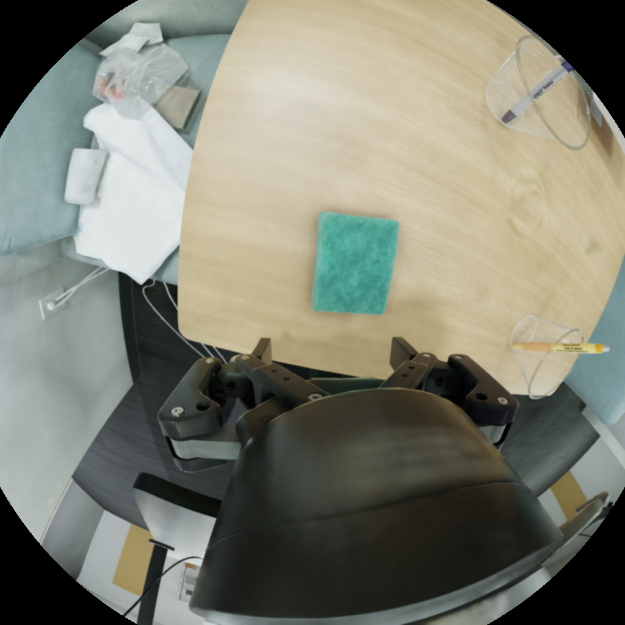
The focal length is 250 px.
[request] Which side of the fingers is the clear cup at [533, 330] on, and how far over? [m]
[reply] From here, 0.232 metres to the right.
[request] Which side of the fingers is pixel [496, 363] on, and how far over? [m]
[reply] From here, 0.229 metres to the right.
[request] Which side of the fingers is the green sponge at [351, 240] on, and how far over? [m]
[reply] From here, 0.015 metres to the right.
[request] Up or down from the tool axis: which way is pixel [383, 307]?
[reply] To aim directly at pixel [383, 307], the end effector must shift, in its own frame, up.
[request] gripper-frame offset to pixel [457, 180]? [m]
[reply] It's 0.109 metres to the right, 0.139 metres up and 0.008 metres forward.
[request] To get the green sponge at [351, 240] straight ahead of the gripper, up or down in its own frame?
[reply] Go up.
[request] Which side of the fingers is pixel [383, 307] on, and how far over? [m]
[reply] From here, 0.045 metres to the right.
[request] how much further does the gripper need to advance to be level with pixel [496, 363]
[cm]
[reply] Approximately 6.3 centimetres.
